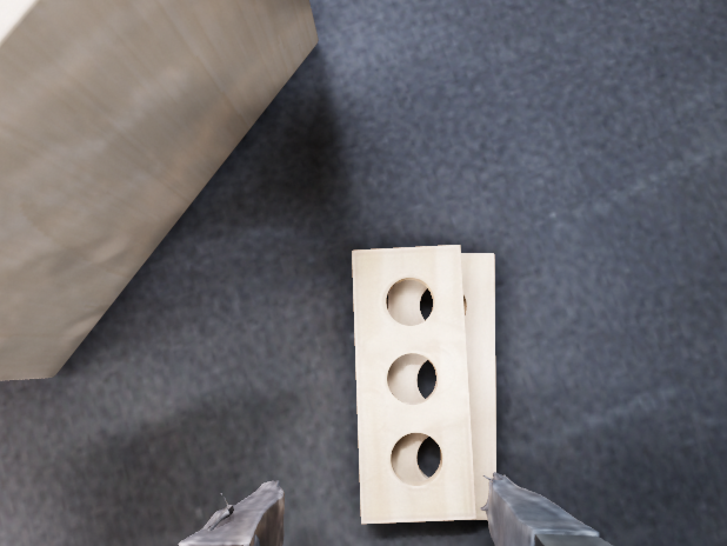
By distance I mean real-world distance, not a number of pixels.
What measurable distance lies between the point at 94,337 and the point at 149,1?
0.10 meters

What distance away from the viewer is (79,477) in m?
0.17

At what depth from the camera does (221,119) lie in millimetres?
157

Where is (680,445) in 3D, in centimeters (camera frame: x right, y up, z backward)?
(8.4, -4.6, -16.1)

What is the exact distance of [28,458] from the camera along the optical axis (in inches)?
6.57

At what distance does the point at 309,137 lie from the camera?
0.576ft

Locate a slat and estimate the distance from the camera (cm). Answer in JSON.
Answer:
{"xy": [378, 278], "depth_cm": 15.9}

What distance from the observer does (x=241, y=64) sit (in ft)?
0.49

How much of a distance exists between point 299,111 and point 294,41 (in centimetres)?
2.0

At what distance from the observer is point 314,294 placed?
0.557ft

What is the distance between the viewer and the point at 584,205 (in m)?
0.17

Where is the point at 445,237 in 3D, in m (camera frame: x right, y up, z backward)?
(0.023, 0.010, -0.171)

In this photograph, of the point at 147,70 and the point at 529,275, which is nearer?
the point at 147,70

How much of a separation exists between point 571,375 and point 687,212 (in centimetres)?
5.6

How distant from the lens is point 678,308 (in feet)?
0.54

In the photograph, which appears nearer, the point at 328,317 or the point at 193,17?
the point at 193,17

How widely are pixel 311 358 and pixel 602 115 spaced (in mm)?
108

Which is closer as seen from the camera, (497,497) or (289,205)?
(497,497)
